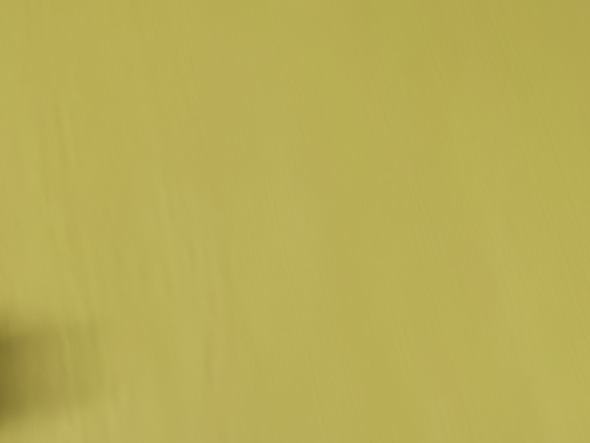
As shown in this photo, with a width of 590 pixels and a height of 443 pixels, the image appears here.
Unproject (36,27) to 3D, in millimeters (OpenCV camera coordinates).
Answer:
(-118, -89, 480)

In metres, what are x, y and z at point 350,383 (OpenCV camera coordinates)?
(0.022, 0.063, 0.413)

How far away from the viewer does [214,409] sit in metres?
0.404

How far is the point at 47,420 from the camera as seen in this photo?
0.397 meters

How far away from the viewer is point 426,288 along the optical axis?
1.423 ft

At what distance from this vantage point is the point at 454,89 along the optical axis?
47.9 centimetres

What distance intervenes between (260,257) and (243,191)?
0.032 metres

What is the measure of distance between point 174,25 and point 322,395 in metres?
0.186

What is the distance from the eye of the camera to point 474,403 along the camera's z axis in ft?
1.355

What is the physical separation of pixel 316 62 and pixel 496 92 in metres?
0.080

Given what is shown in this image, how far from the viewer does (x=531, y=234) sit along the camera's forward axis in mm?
449

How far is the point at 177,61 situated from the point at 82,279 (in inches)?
4.46

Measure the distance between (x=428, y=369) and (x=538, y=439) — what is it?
49mm

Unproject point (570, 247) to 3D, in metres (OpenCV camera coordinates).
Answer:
(0.113, 0.011, 0.447)

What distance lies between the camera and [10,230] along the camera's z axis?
432mm

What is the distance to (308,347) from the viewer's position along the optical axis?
41.8 centimetres

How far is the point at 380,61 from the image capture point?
48.3 cm
